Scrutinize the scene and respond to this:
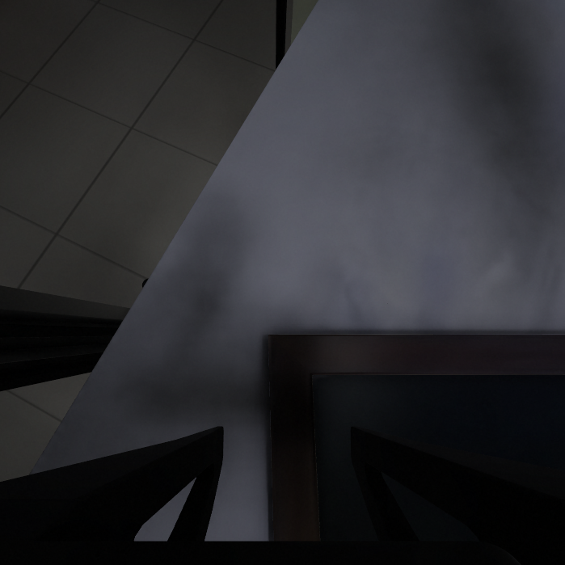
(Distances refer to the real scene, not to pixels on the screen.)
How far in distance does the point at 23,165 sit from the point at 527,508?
165.9 centimetres

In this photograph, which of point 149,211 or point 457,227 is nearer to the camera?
point 457,227

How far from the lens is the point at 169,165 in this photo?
3.353 ft

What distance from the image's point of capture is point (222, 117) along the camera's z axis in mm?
1092

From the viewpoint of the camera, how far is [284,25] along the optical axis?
20.00 inches

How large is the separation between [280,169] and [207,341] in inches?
5.61

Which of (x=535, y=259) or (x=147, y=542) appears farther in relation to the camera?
(x=535, y=259)

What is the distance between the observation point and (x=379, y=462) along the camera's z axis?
0.07 meters

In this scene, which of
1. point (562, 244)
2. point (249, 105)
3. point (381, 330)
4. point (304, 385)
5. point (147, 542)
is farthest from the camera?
point (249, 105)

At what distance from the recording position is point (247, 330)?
0.15 m

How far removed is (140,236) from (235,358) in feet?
3.33

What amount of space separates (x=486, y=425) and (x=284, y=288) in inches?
5.77

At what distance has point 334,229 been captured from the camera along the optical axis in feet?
0.55

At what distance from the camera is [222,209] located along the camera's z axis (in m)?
0.17

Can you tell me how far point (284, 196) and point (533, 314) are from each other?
19.2 cm

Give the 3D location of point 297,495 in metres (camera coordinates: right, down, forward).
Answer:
(0.008, 0.117, 0.115)

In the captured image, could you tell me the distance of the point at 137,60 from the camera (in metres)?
1.15

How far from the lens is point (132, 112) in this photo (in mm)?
1080

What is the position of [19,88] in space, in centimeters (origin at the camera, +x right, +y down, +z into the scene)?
(-130.1, -95.2, 108.9)

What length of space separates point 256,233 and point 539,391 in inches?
8.13

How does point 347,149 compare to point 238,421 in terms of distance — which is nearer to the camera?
point 238,421

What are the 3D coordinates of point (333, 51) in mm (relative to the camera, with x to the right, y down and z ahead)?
(45, -206, 211)

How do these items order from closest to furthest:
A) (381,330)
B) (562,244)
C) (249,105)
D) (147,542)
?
(147,542)
(381,330)
(562,244)
(249,105)
